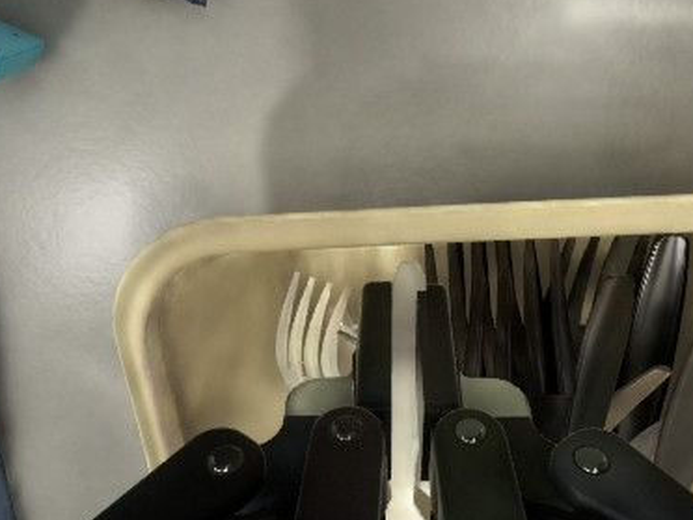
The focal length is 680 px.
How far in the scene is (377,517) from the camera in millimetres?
99

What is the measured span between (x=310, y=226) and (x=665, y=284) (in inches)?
3.73

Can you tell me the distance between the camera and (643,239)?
16.3 centimetres

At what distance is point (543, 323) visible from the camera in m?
0.17

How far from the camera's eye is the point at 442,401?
119mm

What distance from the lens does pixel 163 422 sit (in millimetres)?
150

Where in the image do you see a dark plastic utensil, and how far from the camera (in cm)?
[591,381], 16.2 cm

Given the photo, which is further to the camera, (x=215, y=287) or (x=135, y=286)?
(x=215, y=287)

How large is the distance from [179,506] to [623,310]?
0.346 feet

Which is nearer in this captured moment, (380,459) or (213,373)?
(380,459)

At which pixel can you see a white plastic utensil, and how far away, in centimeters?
(636, 396), 16.9 centimeters

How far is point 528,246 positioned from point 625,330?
1.19 inches

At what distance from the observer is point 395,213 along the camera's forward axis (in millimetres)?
126

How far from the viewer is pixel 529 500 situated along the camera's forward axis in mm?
106

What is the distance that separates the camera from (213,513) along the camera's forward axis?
10.2 centimetres

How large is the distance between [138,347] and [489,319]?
0.268 ft

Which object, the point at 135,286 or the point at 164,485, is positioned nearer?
the point at 164,485

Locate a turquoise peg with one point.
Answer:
[8, 54]

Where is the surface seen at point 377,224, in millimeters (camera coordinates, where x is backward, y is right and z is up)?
(-126, 6, 7)

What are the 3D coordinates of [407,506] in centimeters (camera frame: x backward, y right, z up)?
(-18.9, 1.7, -6.8)

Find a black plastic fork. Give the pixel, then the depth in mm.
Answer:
[539, 394], 165 mm
